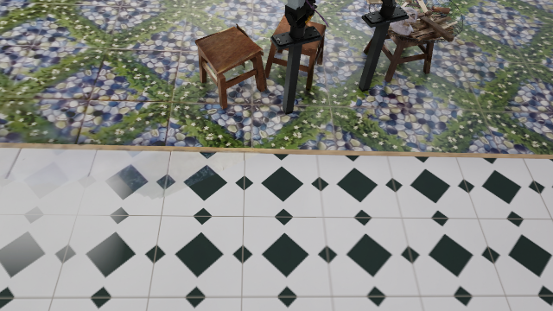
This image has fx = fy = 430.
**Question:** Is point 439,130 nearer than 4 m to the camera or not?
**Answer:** Yes.

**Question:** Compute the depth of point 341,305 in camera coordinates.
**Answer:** That's 1.46 m.

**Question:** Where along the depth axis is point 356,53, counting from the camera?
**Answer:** It's about 2.51 m away.

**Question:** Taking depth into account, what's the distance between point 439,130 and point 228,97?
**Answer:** ~1.09 m

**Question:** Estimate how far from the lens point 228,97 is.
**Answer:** That's 2.23 m.

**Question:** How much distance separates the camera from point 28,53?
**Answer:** Its depth is about 2.33 m.

